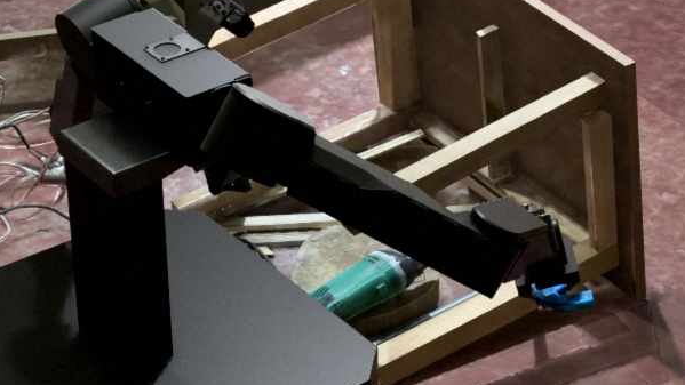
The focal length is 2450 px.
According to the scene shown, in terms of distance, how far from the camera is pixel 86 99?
3.826m

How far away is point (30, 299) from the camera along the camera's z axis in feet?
12.630

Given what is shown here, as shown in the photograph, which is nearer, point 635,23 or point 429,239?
point 429,239

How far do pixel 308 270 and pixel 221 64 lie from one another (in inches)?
32.82

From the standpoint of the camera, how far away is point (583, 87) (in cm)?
405.9

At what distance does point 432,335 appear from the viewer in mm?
4091

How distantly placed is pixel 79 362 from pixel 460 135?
1145 mm

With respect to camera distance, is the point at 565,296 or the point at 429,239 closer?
the point at 429,239

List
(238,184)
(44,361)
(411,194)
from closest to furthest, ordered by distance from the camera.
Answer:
(411,194) < (44,361) < (238,184)

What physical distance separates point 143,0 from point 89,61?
122.5 cm

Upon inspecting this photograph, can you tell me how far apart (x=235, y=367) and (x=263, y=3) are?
151.9 cm

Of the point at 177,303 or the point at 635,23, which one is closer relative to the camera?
the point at 177,303

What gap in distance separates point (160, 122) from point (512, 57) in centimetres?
97.3

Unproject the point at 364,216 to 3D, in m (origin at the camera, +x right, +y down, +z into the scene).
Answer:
(0.030, 0.034, 3.433)

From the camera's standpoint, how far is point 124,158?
11.541 ft

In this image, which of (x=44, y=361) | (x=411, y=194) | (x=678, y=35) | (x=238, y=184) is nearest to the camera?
(x=411, y=194)

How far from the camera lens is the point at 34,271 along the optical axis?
3918 mm

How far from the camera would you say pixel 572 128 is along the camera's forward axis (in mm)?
4223

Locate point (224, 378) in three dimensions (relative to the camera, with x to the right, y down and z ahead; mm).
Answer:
(-177, 280, 3668)

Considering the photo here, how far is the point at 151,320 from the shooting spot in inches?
144.02

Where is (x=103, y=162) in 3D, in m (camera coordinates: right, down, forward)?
(-0.343, -0.043, 3.508)

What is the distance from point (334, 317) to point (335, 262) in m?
0.497

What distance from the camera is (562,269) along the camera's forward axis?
384.7 cm
